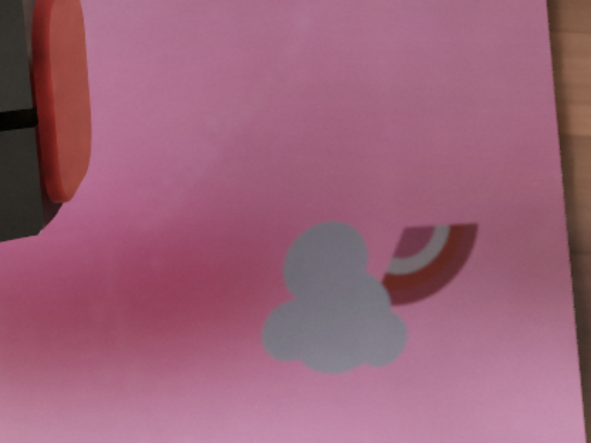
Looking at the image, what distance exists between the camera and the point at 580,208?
0.95 meters

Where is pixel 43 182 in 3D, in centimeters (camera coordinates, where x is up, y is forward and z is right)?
(0.6, 14.0, -3.9)

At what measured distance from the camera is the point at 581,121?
1.00 m

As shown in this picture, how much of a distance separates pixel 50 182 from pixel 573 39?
101.0cm

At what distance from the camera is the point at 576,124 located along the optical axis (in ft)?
3.27

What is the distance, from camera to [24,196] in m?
0.14

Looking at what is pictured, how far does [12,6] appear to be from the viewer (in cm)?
12.7

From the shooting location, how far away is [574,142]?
3.231ft

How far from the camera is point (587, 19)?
1066 millimetres

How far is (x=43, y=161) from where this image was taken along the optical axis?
13.9 centimetres

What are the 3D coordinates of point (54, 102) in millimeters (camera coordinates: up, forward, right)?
(18, 136, -37)

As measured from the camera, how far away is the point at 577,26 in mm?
1061

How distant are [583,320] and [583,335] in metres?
0.02

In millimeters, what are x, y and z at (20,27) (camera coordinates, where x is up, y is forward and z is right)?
(28, 129, -40)
